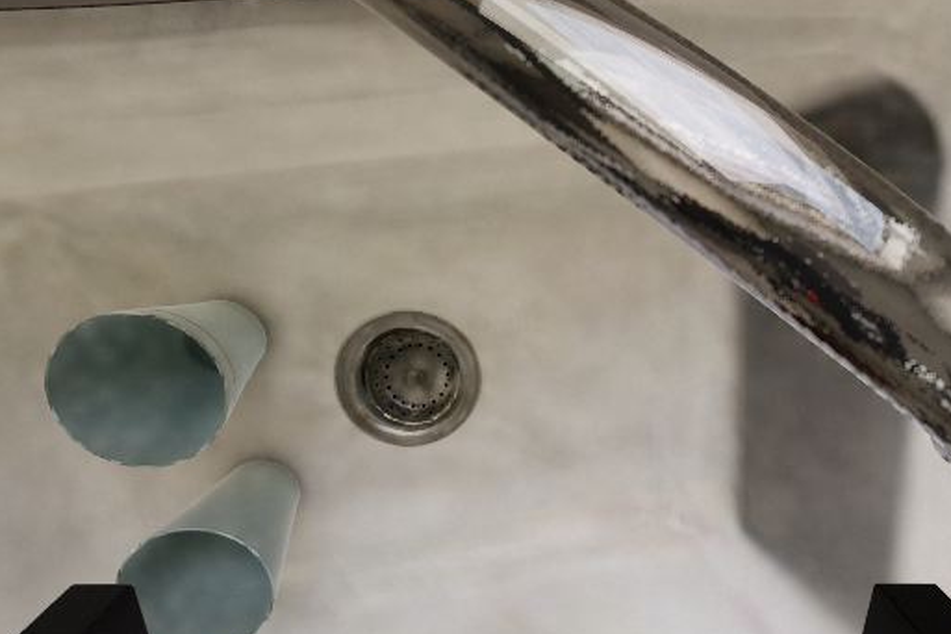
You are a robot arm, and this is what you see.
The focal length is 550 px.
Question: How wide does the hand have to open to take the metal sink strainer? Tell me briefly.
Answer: The metal sink strainer has a width of 7.8 centimeters.

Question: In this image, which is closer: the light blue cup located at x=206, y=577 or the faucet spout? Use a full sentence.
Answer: Comparing how far the light blue cup located at x=206, y=577 and the faucet spout are from the camera, the nearer is the faucet spout.

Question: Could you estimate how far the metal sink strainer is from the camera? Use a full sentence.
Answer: In camera coordinates, the metal sink strainer has a depth of 47.3 centimeters.

